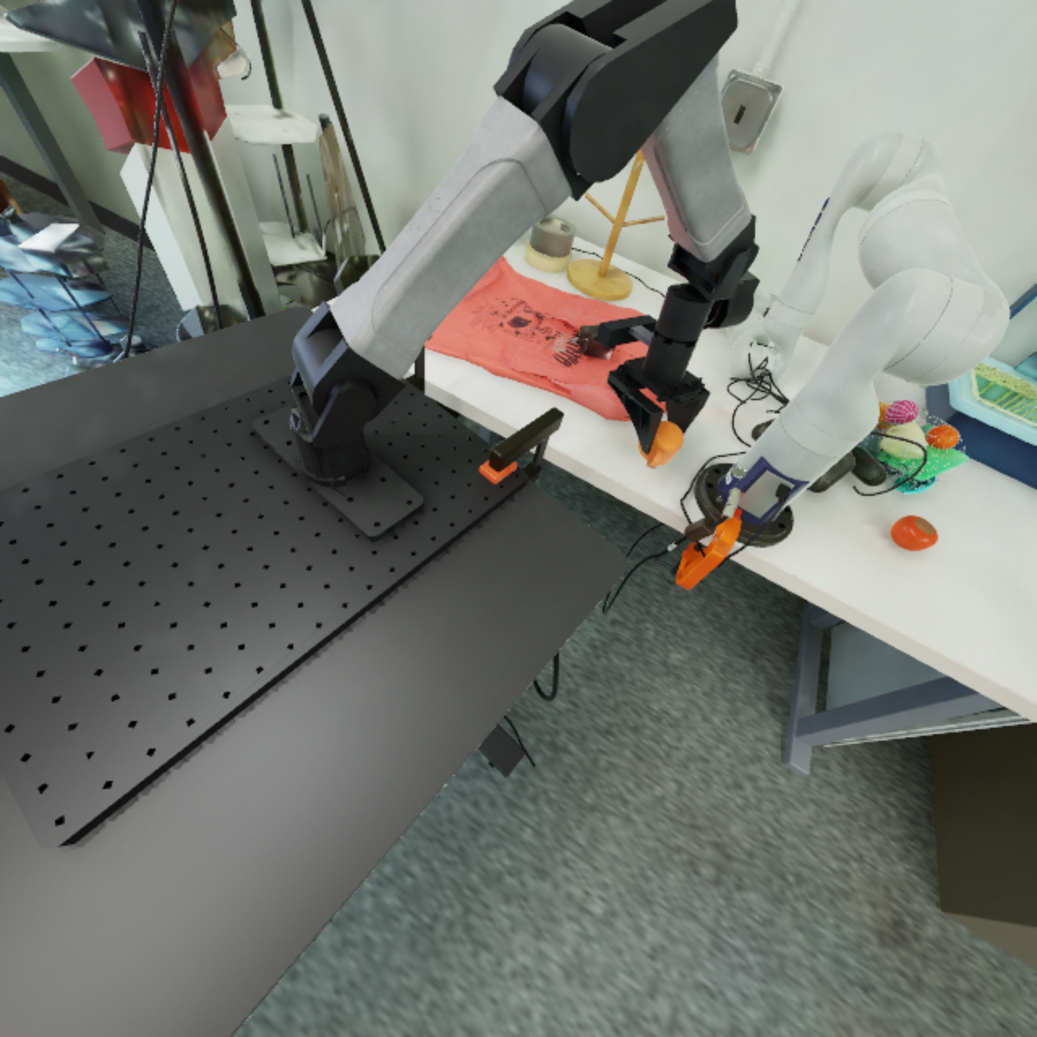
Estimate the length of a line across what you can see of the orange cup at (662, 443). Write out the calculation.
Real size ≈ 6.4 cm
Opposite edges: (646, 459), (680, 428)
Size in pixels = √((680 − 646)² + (459 − 428)²) = 46 px
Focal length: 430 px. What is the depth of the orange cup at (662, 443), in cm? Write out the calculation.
Depth = focal length × real size / size in pixels = 430 × 6.4 / 46 = 59.8 cm
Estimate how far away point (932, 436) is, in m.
0.745
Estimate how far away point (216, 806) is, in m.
0.292
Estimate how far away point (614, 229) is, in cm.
93.6
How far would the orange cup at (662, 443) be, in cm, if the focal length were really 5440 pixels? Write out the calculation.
Depth = focal length × real size / size in pixels = 5440 × 6.4 / 46 = 756.9 cm
